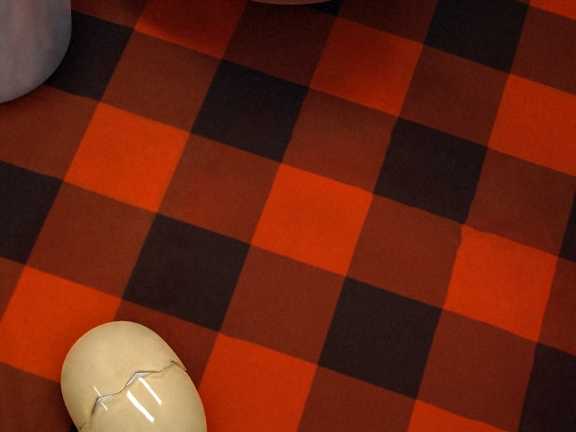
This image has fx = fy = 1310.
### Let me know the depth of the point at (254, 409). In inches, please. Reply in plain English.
The point at (254, 409) appears at a camera distance of 19.7in.

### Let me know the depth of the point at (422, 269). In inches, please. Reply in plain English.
The point at (422, 269) appears at a camera distance of 21.1in.

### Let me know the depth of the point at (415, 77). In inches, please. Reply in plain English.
The point at (415, 77) appears at a camera distance of 22.8in.

